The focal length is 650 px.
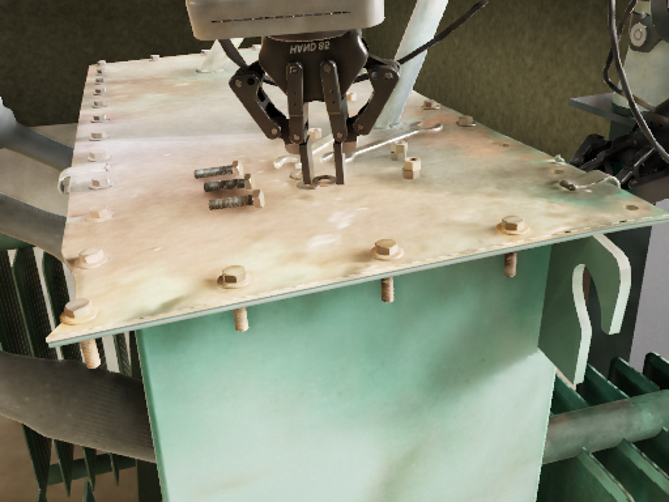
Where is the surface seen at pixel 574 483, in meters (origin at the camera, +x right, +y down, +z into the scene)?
(0.265, 0.257, 0.720)

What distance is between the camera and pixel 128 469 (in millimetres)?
1715

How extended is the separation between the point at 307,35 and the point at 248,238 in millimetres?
154

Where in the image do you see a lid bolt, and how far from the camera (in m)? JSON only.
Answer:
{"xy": [84, 310], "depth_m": 0.399}

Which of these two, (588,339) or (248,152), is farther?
(248,152)

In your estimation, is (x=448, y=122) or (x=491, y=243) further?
(x=448, y=122)

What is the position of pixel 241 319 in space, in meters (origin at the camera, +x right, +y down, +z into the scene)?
(-0.064, 0.047, 0.444)

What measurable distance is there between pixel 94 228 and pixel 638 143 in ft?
1.829

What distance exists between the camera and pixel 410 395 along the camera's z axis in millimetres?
551

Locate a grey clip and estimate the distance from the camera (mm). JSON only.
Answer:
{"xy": [582, 182], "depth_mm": 554}

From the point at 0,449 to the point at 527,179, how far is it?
68.91 inches

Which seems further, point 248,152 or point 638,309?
point 638,309

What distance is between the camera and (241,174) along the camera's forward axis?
61.7 centimetres

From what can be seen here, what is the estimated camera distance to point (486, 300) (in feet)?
1.755

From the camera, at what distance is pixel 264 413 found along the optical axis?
51.2cm

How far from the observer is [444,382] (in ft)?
1.828

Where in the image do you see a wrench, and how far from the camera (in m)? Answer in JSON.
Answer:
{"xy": [413, 130], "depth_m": 0.715}

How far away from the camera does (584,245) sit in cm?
49.2

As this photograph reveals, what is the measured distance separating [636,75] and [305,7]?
0.793 meters

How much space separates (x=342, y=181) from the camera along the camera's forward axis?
54.6 centimetres
